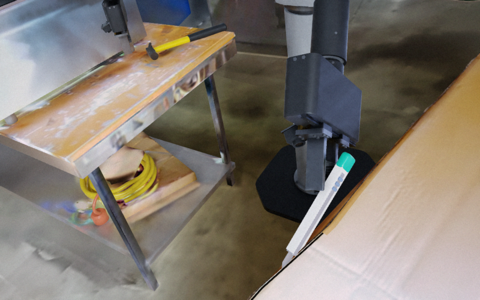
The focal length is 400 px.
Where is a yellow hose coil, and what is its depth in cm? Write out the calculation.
Position in the image: (144, 178)
Opposite edges: (120, 199), (154, 161)
Size in the image = √((154 − 120)² + (199 − 161)²) = 51 px
Physical size ≈ 22.4 cm
Distance from the camera = focal length × physical size / size in the image = 400 × 22.4 / 51 = 175.7 cm
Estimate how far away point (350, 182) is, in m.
1.76
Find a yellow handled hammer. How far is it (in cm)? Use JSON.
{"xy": [160, 48], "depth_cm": 137.8}
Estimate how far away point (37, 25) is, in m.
1.11
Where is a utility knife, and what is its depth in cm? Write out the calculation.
Position in the image: (316, 208)
Opposite edges: (282, 267), (342, 167)
Size in the image = √((342 − 282)² + (267 − 167)²) = 117 px
Physical size ≈ 14.1 cm
Distance from the camera = focal length × physical size / size in the image = 400 × 14.1 / 117 = 48.2 cm
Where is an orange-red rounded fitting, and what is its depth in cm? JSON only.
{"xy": [99, 213], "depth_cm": 161.2}
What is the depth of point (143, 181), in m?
1.68
